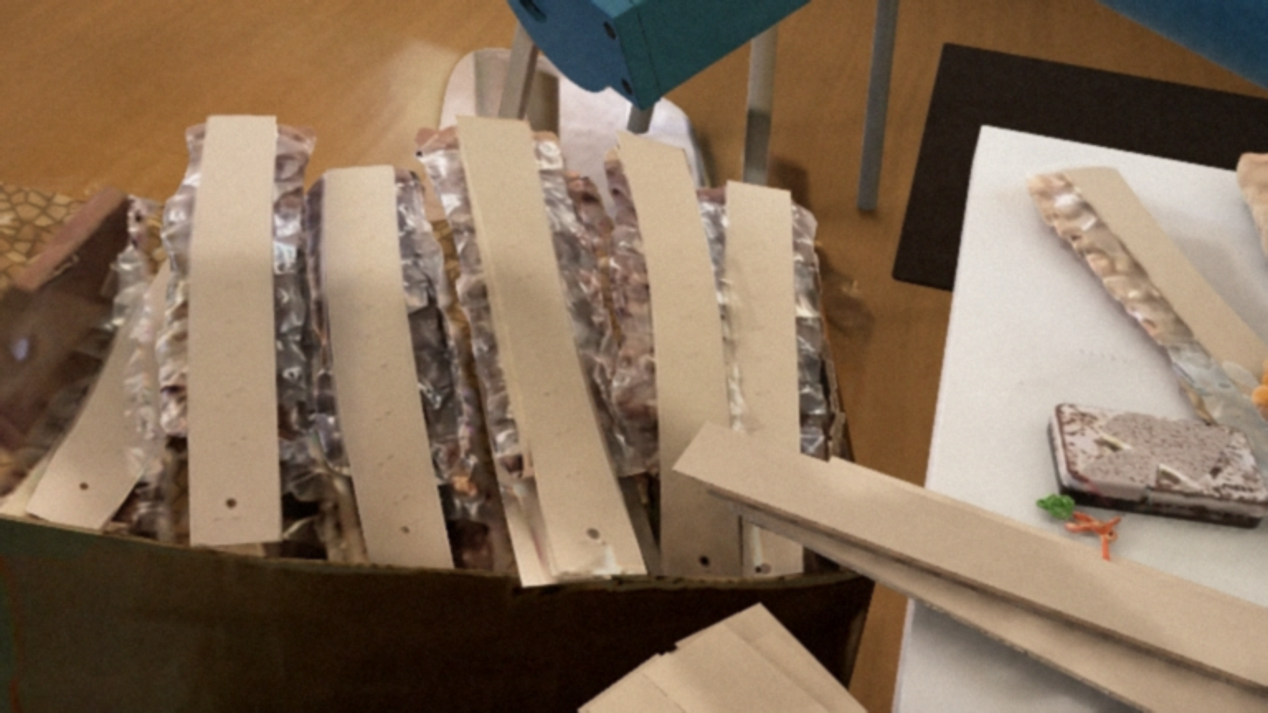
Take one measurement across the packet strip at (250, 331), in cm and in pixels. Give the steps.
Physical size ≈ 7.7 cm
Endpoints: (160, 331), (312, 331)
Size in pixels = 312 - 160 = 152 px
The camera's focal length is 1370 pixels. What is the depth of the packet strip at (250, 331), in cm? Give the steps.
Distance = focal length * physical size / size in pixels = 1370 * 7.7 / 152 = 69.4 cm
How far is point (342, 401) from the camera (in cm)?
68.9
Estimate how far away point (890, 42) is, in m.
1.72
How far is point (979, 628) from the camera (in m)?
0.56
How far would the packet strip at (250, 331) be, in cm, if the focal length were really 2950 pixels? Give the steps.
Distance = focal length * physical size / size in pixels = 2950 * 7.7 / 152 = 149.4 cm
